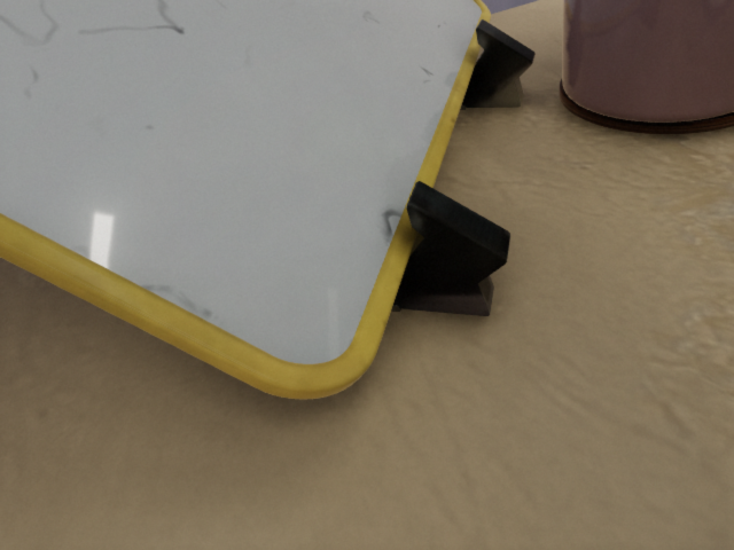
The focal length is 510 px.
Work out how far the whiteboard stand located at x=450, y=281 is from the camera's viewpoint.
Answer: 5.8 inches.
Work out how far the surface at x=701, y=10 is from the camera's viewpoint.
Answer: 6.9 inches.
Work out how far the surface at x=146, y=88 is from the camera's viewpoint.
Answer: 5.5 inches.
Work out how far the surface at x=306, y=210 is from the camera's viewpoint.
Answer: 5.4 inches.
